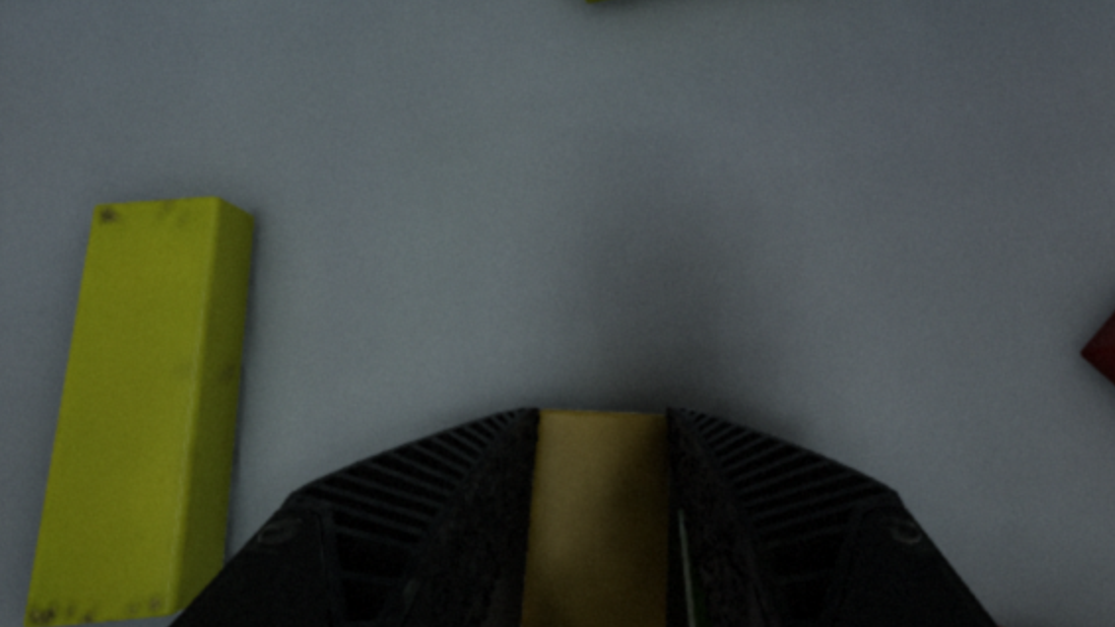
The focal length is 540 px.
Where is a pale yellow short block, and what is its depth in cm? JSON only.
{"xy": [617, 464], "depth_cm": 11.7}
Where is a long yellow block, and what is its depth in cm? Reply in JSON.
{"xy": [150, 316], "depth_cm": 12.4}
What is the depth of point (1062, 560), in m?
0.13
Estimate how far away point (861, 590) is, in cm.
6.3
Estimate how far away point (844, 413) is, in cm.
13.5
